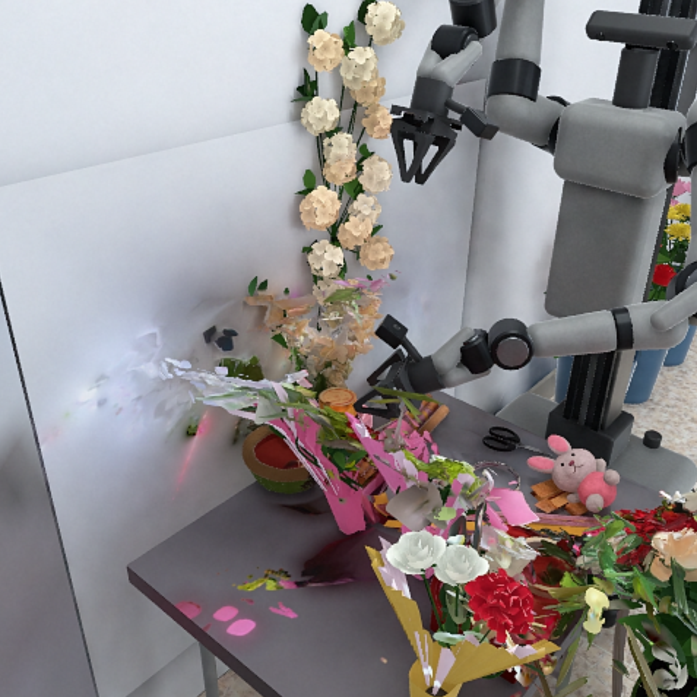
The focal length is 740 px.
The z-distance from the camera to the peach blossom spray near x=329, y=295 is 1155 mm.
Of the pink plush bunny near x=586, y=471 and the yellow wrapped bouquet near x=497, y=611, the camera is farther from the pink plush bunny.
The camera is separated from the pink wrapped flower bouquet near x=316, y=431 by 932 mm.
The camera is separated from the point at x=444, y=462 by 850 mm.
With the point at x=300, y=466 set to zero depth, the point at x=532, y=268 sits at 713 mm.
